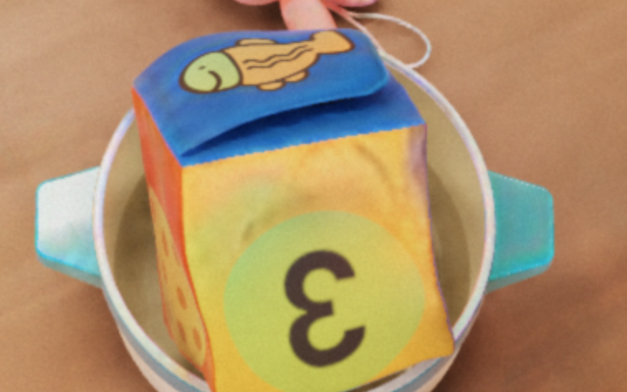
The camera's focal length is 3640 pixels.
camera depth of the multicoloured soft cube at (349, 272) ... 1.073 metres
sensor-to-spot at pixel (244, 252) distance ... 1.063 metres
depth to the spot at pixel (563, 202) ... 1.184 metres
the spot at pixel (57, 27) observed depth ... 1.201 metres
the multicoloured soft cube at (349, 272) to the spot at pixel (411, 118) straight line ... 0.049 metres
